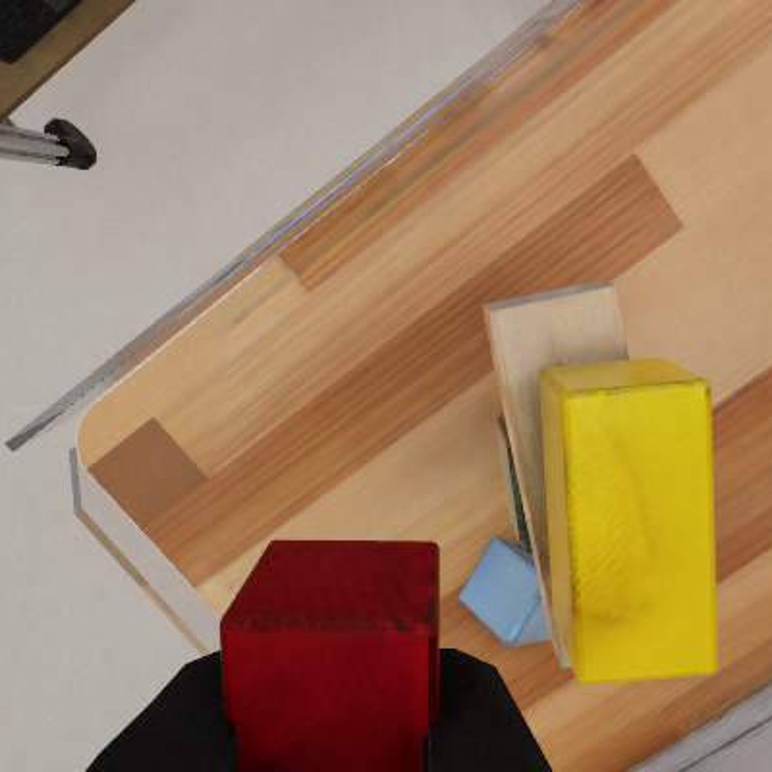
### The yellow block near 628,441 width?
4cm

### I'd like the real length of the yellow block near 628,441, please.
6cm

### How much is the distance from the yellow block near 628,441 to the wooden plank block near 543,330?
4cm

### Range to the yellow block near 628,441?
14cm

